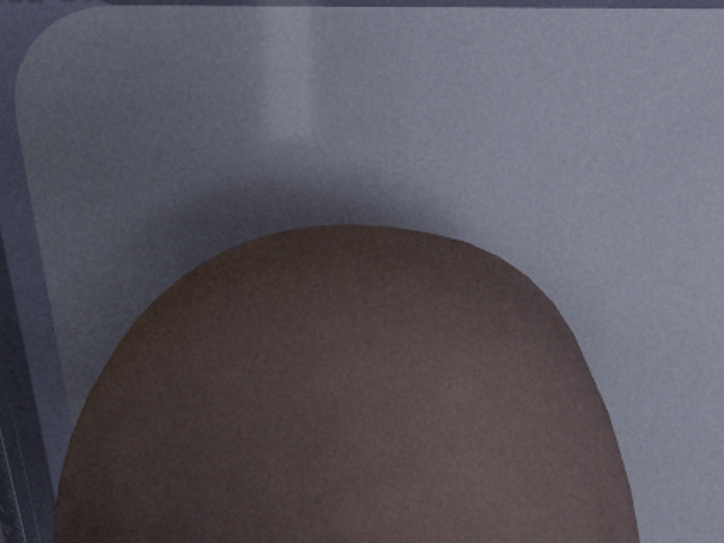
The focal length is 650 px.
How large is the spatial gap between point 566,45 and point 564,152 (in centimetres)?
2.8

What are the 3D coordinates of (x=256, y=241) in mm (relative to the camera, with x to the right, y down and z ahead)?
(-19, -7, 120)

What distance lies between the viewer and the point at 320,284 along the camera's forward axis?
105 millimetres

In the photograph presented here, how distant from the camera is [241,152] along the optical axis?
164 mm

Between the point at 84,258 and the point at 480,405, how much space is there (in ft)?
0.420

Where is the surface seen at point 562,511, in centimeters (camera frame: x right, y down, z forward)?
(2.8, 3.1, 9.8)

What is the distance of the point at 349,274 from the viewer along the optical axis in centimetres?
10.5

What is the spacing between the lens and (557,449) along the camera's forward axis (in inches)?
3.90

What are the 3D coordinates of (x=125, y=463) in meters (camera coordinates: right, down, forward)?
(-0.036, 0.028, 0.109)

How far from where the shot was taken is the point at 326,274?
4.17 inches

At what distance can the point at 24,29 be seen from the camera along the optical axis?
0.482 feet

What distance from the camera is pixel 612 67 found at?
0.150 meters

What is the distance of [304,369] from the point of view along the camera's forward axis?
0.323 ft

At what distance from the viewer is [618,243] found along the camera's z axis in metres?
0.176
